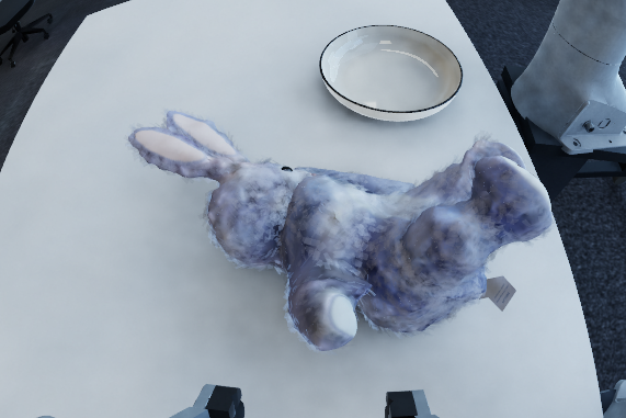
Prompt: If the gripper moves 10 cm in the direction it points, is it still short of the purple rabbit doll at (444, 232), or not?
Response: no

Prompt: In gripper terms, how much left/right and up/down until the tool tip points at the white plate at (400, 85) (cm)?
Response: right 8.5 cm and up 17.6 cm

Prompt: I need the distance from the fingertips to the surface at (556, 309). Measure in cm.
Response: ~28.4 cm

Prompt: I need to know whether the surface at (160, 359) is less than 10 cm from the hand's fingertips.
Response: no

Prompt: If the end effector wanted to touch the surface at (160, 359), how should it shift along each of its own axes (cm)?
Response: left 16.0 cm, down 9.0 cm and forward 14.1 cm

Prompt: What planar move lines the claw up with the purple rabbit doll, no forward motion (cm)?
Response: right 7.0 cm and up 5.1 cm

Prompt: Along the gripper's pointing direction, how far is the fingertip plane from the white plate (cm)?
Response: ~34.7 cm

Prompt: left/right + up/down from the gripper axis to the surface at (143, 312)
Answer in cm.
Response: left 18.7 cm and down 5.6 cm

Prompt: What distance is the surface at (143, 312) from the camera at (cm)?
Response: ~31.0 cm

